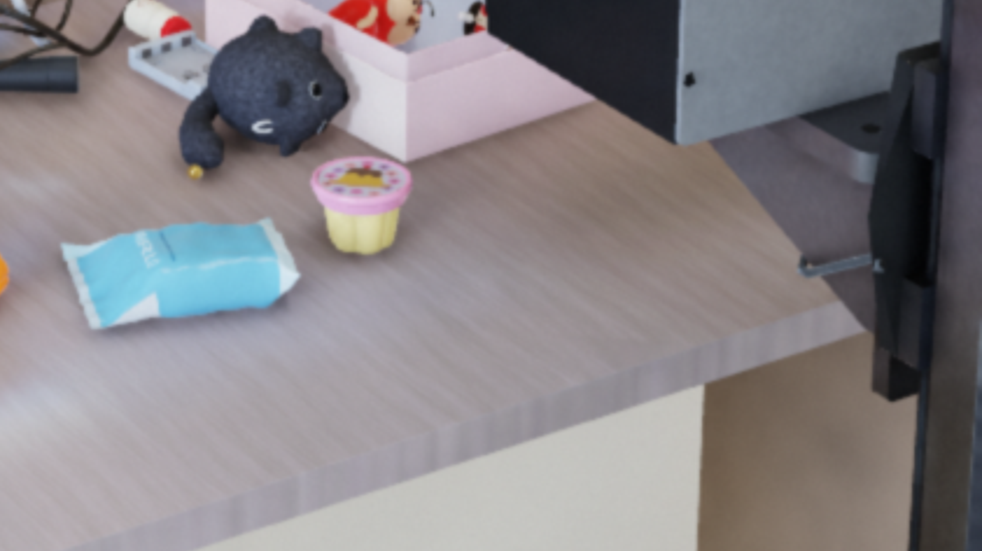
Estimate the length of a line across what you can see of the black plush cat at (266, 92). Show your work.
Real size: about 10.7 cm
Edges: (185, 160), (321, 47)
Apparent size = sqrt((321 - 185)^2 + (160 - 47)^2) = 177 px
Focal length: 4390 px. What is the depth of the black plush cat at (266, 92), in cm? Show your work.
Distance from the camera = focal length * real size / apparent size = 4390 * 10.7 / 177 = 265.4 cm
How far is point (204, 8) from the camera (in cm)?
279.6
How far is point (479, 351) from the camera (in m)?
2.365
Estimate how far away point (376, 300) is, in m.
2.421
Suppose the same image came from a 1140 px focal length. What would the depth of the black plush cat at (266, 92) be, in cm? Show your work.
Distance from the camera = focal length * real size / apparent size = 1140 * 10.7 / 177 = 68.9 cm
